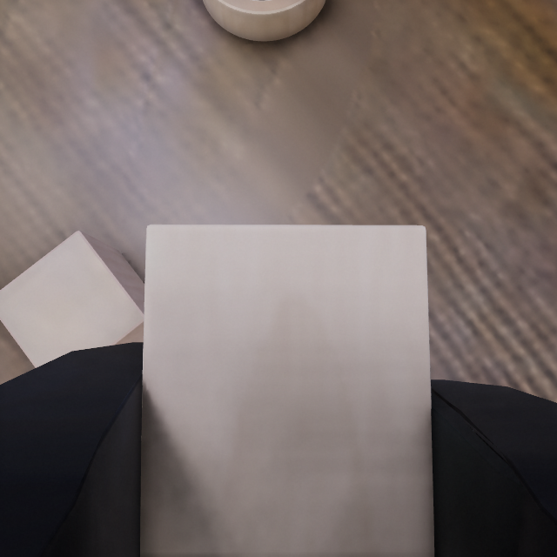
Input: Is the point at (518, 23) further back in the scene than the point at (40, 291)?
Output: yes
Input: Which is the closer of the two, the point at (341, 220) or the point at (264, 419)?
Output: the point at (264, 419)
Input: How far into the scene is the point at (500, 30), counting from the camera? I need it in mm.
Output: 170 millimeters
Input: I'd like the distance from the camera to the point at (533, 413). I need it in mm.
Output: 51 millimeters
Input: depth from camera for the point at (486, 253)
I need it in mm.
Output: 162 millimeters
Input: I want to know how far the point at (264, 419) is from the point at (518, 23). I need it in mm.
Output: 168 millimeters
